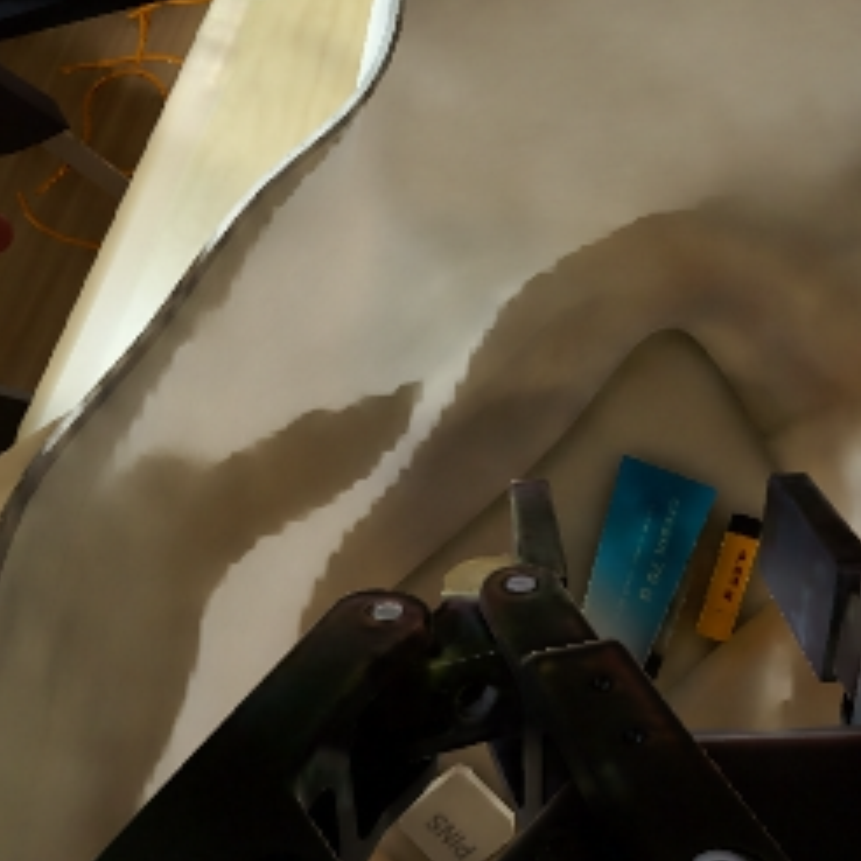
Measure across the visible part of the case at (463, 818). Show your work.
True size ≈ 4.1 cm
Endpoints: (427, 855), (491, 791)
Apparent size = √((491 - 427)² + (855 - 791)²) = 91 px
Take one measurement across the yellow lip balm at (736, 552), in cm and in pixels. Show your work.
True size ≈ 4.7 cm
Endpoints: (720, 608), (748, 515)
Apparent size = √((748 - 720)² + (608 - 515)²) = 97 px
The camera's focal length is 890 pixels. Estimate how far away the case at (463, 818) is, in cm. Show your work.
Distance from the camera = focal length × true size / apparent size = 890 × 4.1 / 91 = 40.1 cm
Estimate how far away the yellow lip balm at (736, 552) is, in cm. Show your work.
Distance from the camera = focal length × true size / apparent size = 890 × 4.7 / 97 = 43.1 cm
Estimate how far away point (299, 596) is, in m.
0.318
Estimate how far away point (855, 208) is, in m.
0.192
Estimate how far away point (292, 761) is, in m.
0.091
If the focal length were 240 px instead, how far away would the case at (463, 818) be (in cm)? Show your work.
Distance from the camera = focal length × true size / apparent size = 240 × 4.1 / 91 = 10.8 cm
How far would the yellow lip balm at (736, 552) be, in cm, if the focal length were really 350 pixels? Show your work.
Distance from the camera = focal length × true size / apparent size = 350 × 4.7 / 97 = 17.0 cm
